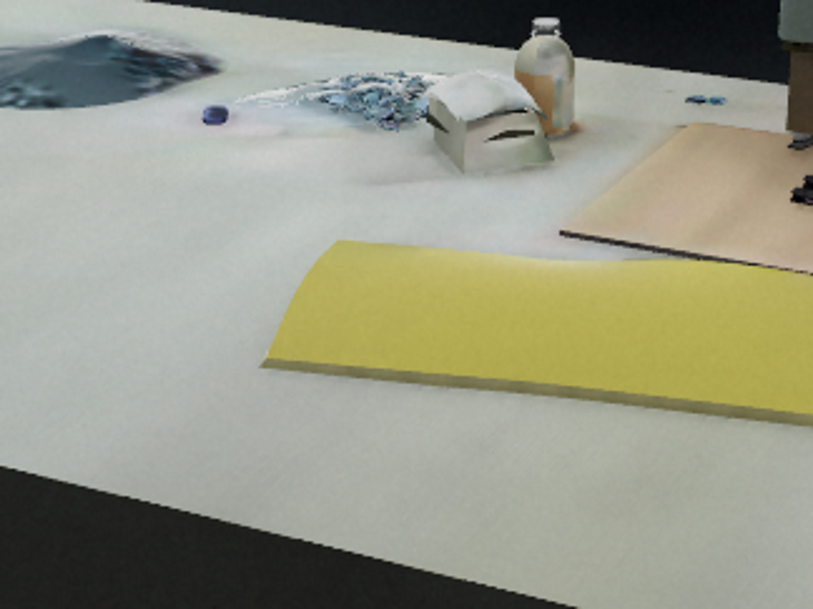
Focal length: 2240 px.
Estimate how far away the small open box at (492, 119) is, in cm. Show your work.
Actual size ≈ 11.7 cm
Endpoints: (434, 131), (541, 111)
Size in pixels = √((541 − 434)² + (131 − 111)²) = 109 px
Distance from the camera = focal length × actual size ÷ size in pixels = 2240 × 11.7 ÷ 109 = 240.4 cm
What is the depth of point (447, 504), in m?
1.662
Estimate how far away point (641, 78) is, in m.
2.624
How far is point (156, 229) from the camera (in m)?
2.197
